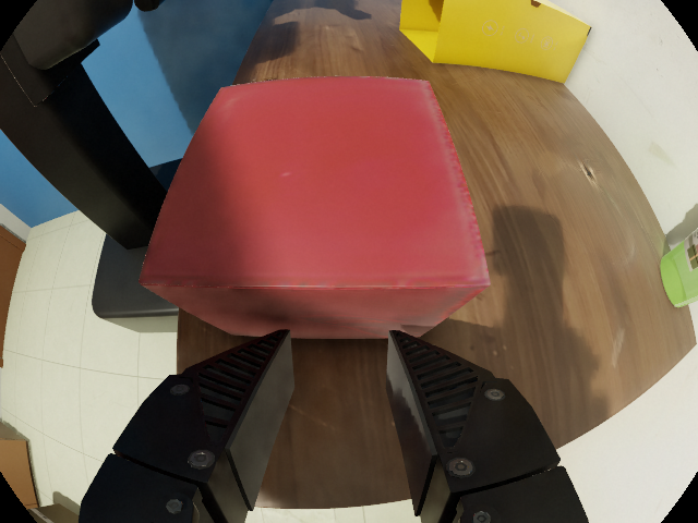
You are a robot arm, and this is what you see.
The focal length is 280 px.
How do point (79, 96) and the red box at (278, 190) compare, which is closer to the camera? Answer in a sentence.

The red box at (278, 190) is the nearer one.

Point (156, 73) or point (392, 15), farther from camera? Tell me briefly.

Point (156, 73).

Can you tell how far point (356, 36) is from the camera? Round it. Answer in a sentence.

I'd say 32 cm.

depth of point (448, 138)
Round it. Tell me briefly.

About 10 cm from the camera.

